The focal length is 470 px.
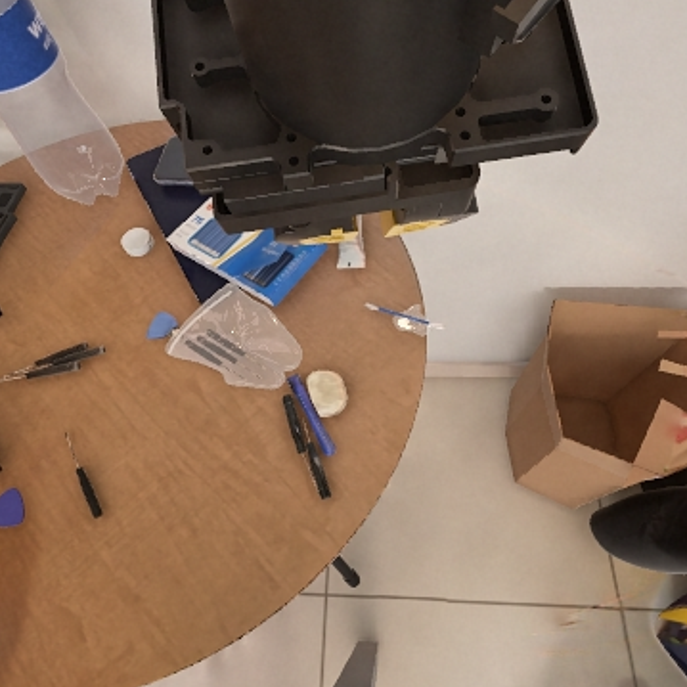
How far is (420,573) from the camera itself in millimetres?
1022

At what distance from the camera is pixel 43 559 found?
36.2 cm

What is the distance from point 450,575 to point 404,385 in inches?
31.26

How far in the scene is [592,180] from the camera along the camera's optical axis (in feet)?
2.157

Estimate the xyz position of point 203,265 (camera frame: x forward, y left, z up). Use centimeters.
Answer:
(47.0, 13.8, 7.7)

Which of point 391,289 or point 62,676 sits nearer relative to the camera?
point 62,676

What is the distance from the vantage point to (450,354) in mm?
1152

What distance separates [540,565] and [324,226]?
43.40 inches

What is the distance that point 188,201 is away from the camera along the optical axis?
0.517 m

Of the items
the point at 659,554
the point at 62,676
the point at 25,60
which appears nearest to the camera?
the point at 62,676

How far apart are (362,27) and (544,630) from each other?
3.823 ft

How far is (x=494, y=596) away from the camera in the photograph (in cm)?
98.8

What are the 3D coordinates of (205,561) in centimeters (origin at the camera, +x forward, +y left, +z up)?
(35.1, 10.4, -16.5)

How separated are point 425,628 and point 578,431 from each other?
583 mm

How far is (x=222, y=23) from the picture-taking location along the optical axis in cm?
12.3

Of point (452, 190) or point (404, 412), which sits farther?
point (404, 412)

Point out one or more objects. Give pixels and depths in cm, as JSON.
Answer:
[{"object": "clear water bottle", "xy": [23, 56], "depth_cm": 39.1}]

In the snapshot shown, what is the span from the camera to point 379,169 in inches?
4.55
